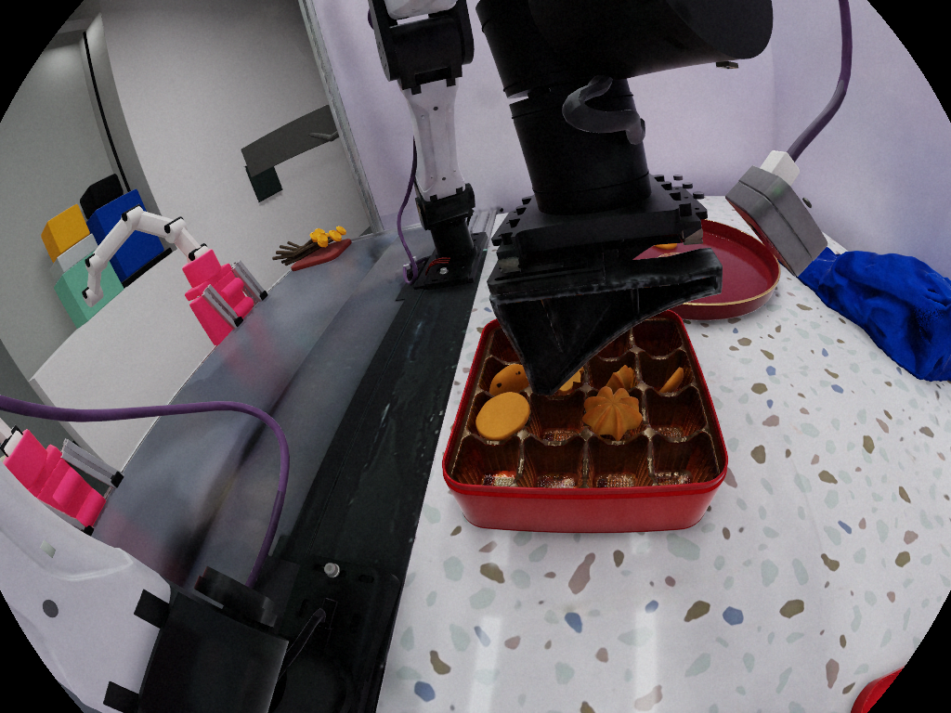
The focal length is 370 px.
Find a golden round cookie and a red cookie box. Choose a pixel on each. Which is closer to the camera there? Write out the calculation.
Golden round cookie: at (513, 408), depth ≈ 26.6 cm
Red cookie box: at (489, 514), depth ≈ 22.8 cm
Depths: 22.8 < 26.6
Answer: red cookie box
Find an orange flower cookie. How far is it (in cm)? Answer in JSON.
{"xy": [616, 408], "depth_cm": 23.3}
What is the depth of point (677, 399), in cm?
24.5
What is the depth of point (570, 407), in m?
0.273
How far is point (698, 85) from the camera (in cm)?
54.3
